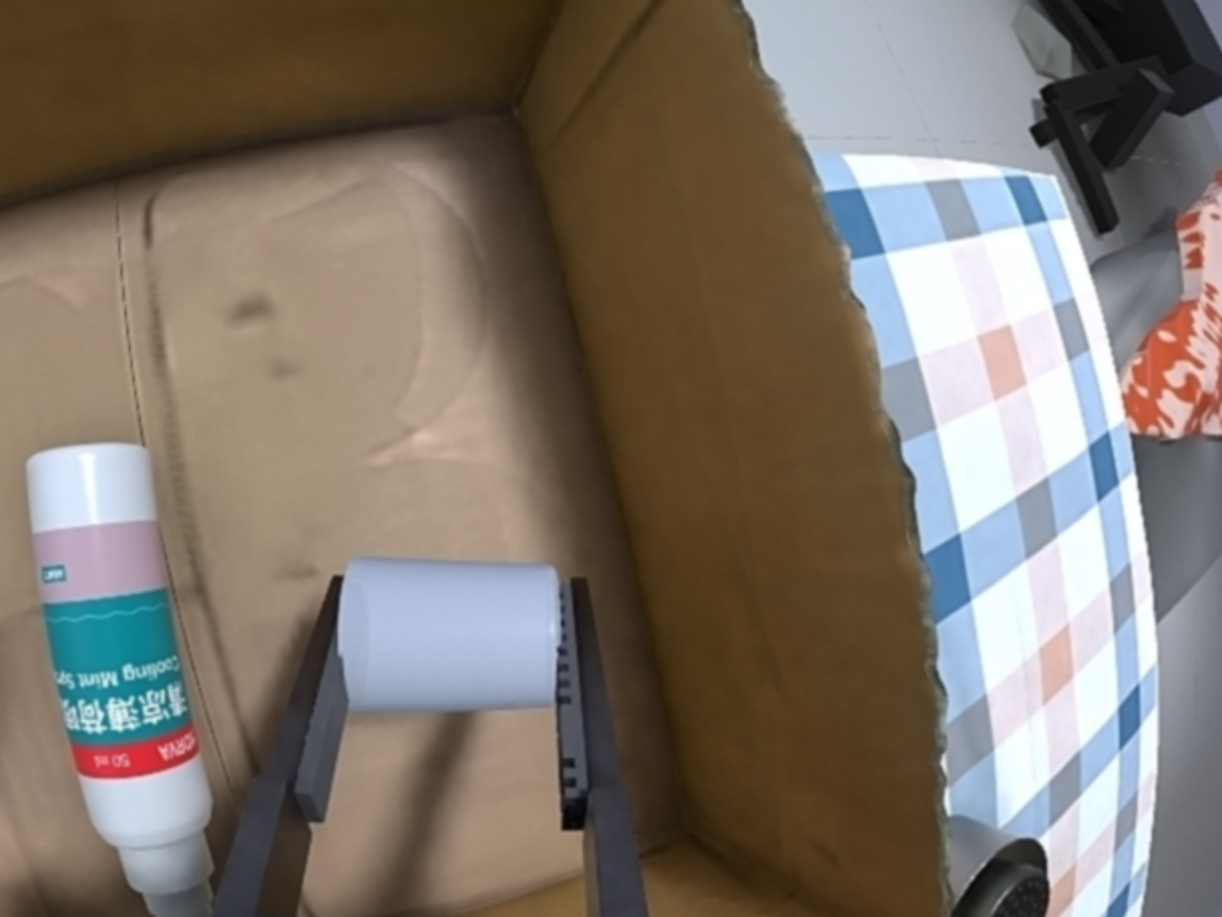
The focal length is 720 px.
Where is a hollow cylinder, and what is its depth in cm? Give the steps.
Position in the image: (507, 614)
Edge pixels: (338, 634), (560, 634)
Apparent span = 560 − 338 = 222 px
True span ≈ 4.3 cm
Depth = focal length × true span / apparent span = 720 × 4.3 / 222 = 13.9 cm
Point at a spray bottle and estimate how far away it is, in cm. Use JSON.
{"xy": [107, 712], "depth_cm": 13.8}
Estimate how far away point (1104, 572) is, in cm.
28.4
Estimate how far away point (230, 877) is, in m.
0.085
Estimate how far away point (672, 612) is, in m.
0.191
